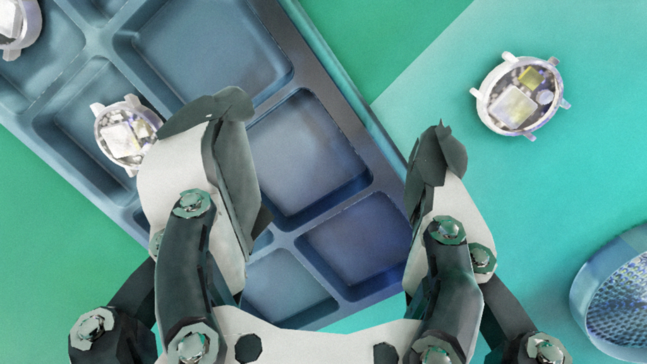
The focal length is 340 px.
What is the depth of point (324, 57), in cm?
15.9
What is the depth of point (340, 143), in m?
0.18
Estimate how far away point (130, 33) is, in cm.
16.0
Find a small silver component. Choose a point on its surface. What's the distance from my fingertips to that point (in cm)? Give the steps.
Where the fingertips would meet: at (335, 135), depth ≈ 13.1 cm
Small silver component: at (522, 83), depth ≈ 16.0 cm
Ahead = object depth − fingertip depth = 16.0 − 13.1 = 2.9 cm
Right of the fingertips ≈ 8.9 cm
Down from the fingertips ≈ -2.8 cm
Straight-line distance = √(ahead² + right² + down²) = √(2.9² + 8.9² + (-2.8)²) = 9.8 cm
